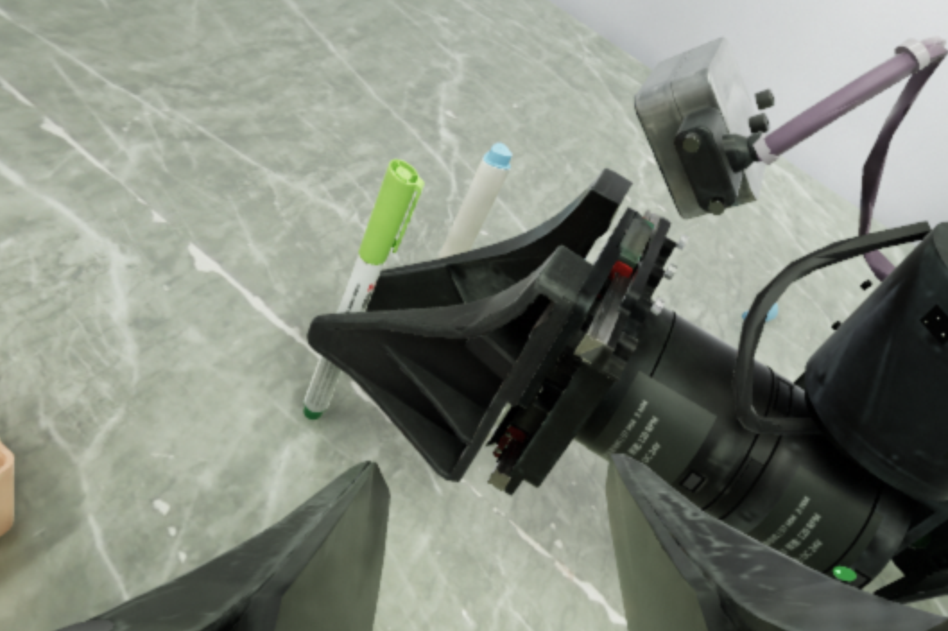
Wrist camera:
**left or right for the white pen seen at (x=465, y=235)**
left

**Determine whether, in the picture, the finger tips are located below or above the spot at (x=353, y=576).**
above

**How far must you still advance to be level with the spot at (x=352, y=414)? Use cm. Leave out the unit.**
13.8

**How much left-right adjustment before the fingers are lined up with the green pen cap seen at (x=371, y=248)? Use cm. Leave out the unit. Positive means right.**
-4.5

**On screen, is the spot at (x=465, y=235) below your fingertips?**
nope

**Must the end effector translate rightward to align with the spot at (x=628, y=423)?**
yep

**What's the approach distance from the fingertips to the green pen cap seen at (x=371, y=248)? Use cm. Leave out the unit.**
12.9

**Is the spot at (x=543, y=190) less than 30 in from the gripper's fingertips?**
yep

